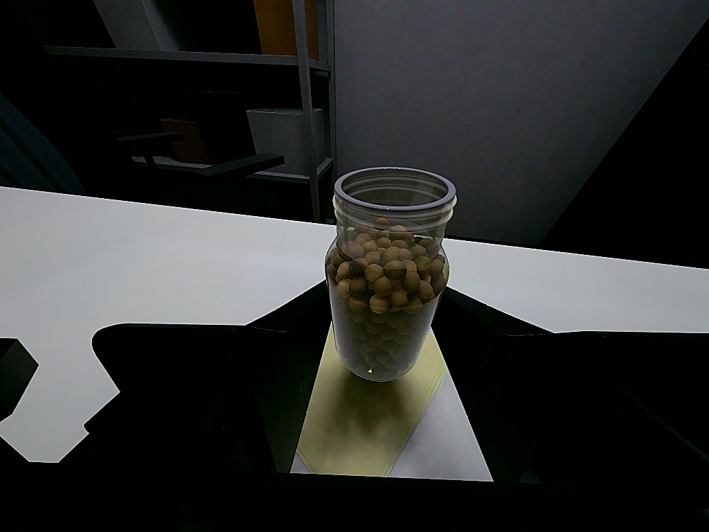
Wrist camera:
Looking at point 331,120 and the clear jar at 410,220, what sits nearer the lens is the clear jar at 410,220.
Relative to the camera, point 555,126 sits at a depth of 41.4 inches.
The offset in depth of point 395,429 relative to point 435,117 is -38.9 inches.
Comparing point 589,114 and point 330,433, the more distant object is point 589,114.
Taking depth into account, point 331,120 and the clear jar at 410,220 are 54.4 inches apart.
